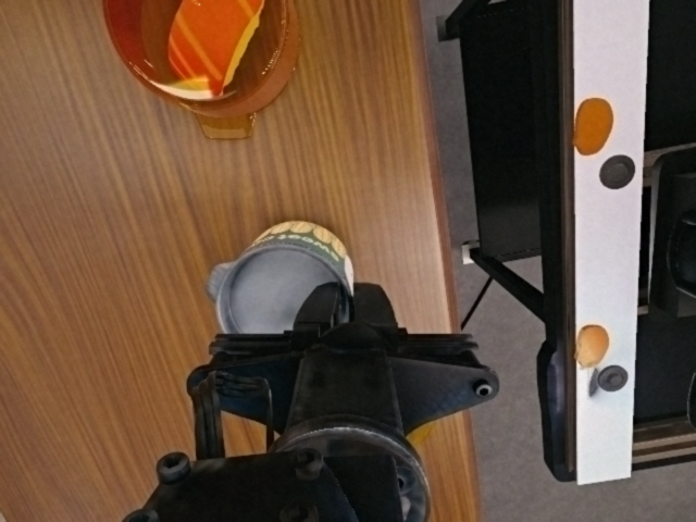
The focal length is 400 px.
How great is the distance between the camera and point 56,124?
0.719 feet

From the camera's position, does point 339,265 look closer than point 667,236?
Yes

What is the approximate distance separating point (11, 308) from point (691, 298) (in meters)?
0.420

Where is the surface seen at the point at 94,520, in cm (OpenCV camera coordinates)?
(-18.8, 19.2, 29.6)

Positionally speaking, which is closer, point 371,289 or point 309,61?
point 371,289

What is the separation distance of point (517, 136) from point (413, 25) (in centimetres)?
53.4

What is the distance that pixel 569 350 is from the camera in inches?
11.90

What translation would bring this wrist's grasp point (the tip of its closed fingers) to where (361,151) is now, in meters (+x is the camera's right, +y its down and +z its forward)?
(0.008, -0.084, 0.032)

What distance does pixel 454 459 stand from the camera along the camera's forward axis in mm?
287

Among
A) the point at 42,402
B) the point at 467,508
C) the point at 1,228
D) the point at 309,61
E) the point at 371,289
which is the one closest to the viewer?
the point at 371,289

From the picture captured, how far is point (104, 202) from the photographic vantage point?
0.231m

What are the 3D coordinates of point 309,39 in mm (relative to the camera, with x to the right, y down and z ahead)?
(-20, -117, 210)

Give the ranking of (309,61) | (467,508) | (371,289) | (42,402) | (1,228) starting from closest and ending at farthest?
(371,289) < (309,61) < (1,228) < (42,402) < (467,508)

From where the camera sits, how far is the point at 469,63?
0.721 meters

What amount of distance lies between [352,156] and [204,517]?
194mm

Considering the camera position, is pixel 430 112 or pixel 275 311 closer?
pixel 275 311

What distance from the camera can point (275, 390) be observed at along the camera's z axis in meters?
0.133

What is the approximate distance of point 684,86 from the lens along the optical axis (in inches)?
10.15

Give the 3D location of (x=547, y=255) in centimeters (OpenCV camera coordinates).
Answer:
(14.8, -0.4, 29.5)

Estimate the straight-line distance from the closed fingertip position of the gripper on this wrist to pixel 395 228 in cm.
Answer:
6.8

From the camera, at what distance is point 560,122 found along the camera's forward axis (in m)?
0.260

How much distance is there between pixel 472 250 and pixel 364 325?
2.616 ft

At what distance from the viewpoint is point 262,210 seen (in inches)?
9.23

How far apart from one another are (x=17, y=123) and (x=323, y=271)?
0.189 metres

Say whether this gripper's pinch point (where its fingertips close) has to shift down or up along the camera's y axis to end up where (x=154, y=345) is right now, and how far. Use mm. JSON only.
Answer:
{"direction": "down", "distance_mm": 32}

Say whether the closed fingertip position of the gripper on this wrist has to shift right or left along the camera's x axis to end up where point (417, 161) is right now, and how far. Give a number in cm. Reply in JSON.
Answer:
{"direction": "right", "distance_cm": 4.0}

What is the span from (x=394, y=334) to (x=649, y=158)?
0.732ft
